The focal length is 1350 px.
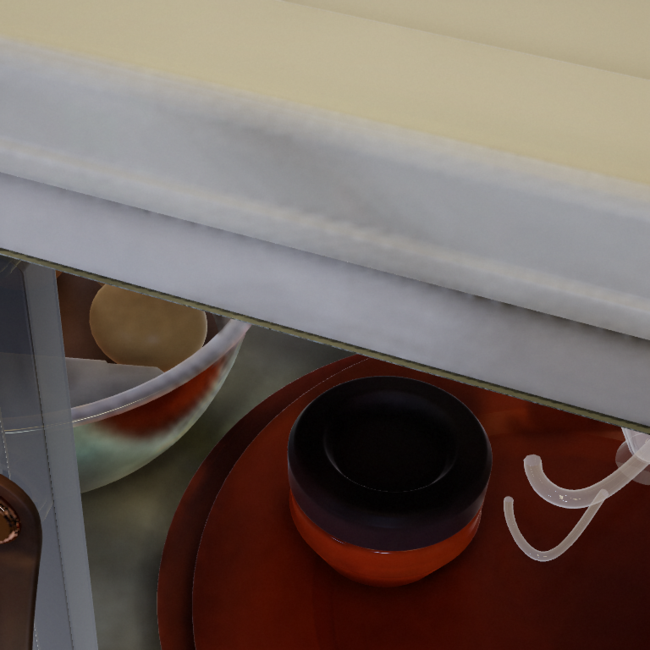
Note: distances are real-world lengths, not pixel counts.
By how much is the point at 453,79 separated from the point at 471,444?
274mm

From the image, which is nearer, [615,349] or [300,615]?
[615,349]

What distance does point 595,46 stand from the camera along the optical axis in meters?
0.204

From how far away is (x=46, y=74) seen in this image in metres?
0.177

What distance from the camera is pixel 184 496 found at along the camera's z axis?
0.468 m

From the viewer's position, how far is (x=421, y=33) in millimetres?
182

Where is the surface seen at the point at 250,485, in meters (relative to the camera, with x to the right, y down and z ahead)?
(-0.026, 0.055, 0.467)

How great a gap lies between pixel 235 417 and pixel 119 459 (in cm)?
7.6

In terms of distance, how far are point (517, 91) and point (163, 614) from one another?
29.6 centimetres

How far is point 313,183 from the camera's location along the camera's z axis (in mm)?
172

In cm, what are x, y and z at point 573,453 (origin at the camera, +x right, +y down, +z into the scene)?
(9.2, 4.8, 50.2)

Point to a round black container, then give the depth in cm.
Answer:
[346, 481], 42.3 cm

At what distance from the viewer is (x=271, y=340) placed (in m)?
0.549

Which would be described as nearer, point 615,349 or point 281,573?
point 615,349

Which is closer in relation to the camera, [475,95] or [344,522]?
[475,95]

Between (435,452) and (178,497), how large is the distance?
101 millimetres

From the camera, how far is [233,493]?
0.463 meters

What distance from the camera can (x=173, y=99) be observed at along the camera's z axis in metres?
0.172
